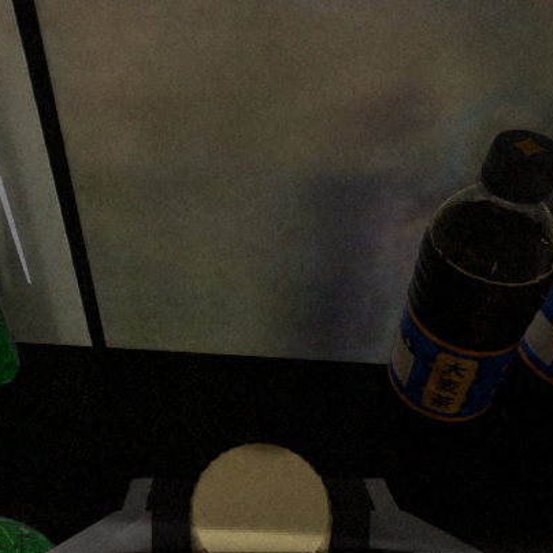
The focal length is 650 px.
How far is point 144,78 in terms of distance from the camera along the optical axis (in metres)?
0.320

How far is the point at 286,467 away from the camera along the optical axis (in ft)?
0.476

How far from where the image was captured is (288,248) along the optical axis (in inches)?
16.02

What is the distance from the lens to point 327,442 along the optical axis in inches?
17.54

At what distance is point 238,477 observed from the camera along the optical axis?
143 millimetres

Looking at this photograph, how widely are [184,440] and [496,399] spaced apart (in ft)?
0.696

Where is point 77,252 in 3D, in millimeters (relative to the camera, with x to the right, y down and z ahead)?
(-131, -16, 418)

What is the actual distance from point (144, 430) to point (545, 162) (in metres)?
0.303

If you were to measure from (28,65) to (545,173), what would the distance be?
0.822 feet

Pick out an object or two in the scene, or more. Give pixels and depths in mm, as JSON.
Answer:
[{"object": "blue label bottle", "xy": [468, 241], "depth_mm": 298}]

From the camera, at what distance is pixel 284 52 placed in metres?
0.309

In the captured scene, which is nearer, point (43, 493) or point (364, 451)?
point (43, 493)

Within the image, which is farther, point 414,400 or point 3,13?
point 414,400

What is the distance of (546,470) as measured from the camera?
443 millimetres

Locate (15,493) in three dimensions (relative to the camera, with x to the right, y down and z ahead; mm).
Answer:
(-163, 134, 408)

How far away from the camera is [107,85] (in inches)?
12.72

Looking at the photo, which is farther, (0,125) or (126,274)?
(126,274)
